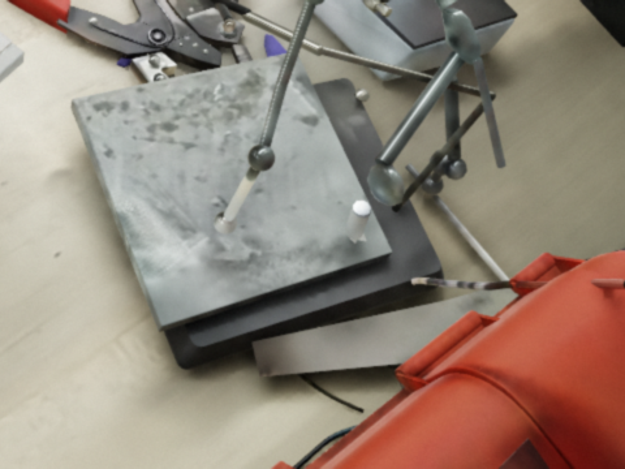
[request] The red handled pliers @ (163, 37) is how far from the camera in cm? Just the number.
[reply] 62.4
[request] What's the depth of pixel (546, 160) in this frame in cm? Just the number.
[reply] 69.2
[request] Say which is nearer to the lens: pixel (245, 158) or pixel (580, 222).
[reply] pixel (245, 158)
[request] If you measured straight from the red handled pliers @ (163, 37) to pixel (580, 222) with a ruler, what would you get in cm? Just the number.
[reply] 30.3
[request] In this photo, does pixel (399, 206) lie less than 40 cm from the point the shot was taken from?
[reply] No.
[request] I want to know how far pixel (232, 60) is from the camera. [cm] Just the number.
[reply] 64.5
